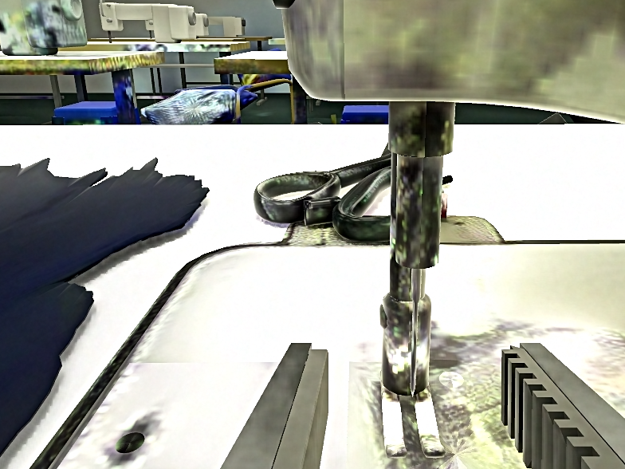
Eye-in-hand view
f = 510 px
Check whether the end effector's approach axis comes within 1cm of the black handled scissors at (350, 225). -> No
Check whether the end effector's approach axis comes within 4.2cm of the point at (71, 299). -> No
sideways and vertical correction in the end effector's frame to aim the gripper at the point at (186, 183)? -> 9.4cm left and 2.9cm up
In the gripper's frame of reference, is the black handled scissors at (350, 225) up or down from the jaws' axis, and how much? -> 1.6cm up
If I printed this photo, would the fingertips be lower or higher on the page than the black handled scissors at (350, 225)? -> Lower
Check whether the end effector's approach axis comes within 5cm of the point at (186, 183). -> No
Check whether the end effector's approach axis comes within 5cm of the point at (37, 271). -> No
